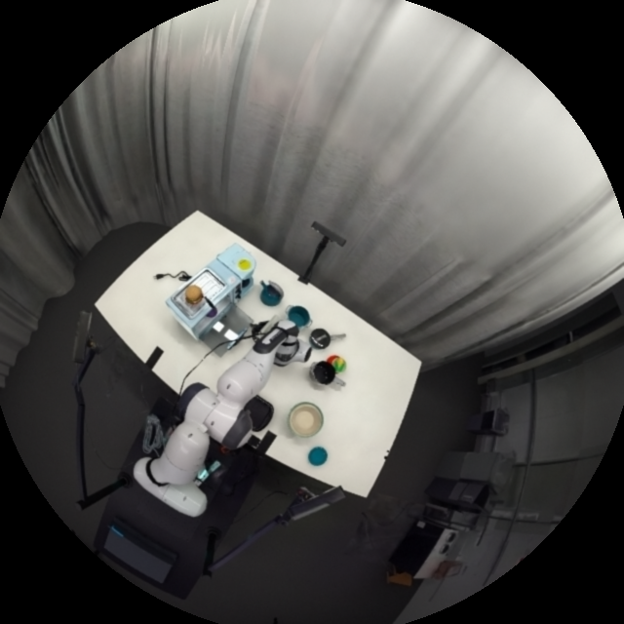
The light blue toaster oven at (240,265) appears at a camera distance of 38.7 inches.
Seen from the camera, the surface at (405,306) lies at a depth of 50.7 inches.
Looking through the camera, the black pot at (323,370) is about 44.1 inches away.
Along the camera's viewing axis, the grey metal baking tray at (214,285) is 36.3 inches out.
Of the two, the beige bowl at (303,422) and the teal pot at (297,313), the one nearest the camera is the beige bowl.
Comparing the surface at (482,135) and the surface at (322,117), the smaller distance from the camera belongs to the surface at (482,135).
